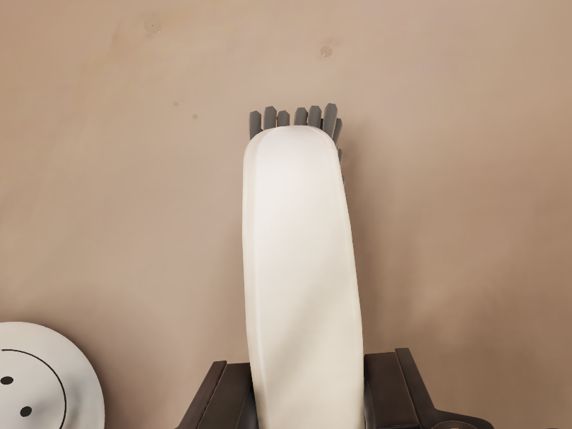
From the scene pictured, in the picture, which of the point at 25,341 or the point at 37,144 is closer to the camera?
the point at 25,341

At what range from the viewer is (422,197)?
230 mm

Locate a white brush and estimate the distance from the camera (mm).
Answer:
[292, 258], 153 mm

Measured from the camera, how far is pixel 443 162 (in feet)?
0.756

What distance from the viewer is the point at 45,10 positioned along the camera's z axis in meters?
0.255

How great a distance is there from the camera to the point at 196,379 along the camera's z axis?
23.4 cm

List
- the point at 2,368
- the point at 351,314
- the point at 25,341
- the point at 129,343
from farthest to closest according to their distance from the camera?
the point at 129,343 > the point at 25,341 > the point at 2,368 > the point at 351,314

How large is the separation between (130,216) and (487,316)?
17.5 cm

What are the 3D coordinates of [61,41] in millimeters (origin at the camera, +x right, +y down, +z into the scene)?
(-112, -87, 253)

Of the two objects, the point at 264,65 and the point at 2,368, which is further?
the point at 264,65

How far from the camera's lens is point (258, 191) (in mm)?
157

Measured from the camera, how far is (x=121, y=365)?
237 millimetres

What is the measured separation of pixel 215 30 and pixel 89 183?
0.319ft

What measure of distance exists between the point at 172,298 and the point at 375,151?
11.9cm

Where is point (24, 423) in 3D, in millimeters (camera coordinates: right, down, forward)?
(-90, 72, 180)

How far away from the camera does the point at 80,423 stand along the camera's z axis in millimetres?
211

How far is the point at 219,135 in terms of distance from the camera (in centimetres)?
24.1

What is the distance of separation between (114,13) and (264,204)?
0.523 feet
